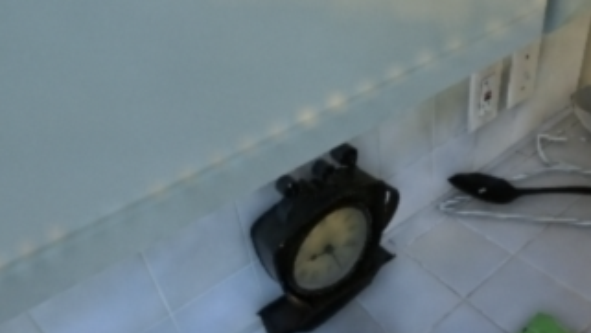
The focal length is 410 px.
Q: what is distance between the black clock at (345, 208) and point (424, 328)
Answer in centimetres.
A: 19.0
Q: Q: distance between the white clothes hanger at (549, 219) and the black serving spoon at (470, 186)? Answer in centimetres.
A: 12.1
Q: Along the viewing direction, how far away is point (479, 184)? Answer in centimetres.
A: 73.6
Q: Say whether the black clock at (345, 208) sits closer to the lens than the white clothes hanger at (549, 219) does. Reply YES or NO.
A: YES
Q: Which one is closer to the lens, the black serving spoon at (470, 186) or point (400, 151), in this image?
A: point (400, 151)
